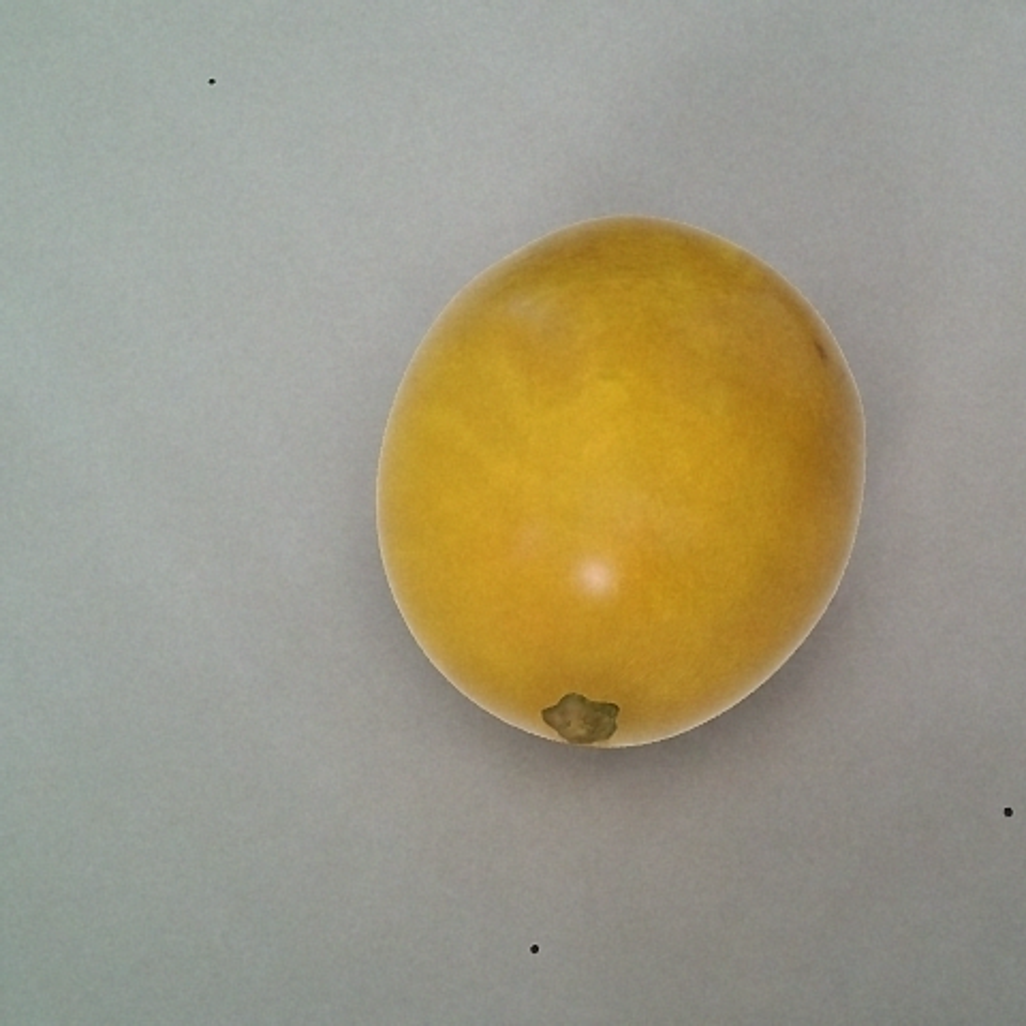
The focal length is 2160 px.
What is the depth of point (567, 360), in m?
0.235
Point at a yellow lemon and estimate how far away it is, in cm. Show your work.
Location: (655, 392)
Edge pixels: (501, 719), (738, 245)
Size in pixels = sqrt((738 - 501)^2 + (719 - 245)^2) = 530 px
Real size ≈ 6.1 cm
Depth = focal length * real size / size in pixels = 2160 * 6.1 / 530 = 24.9 cm
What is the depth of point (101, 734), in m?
0.265
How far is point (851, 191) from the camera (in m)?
0.339
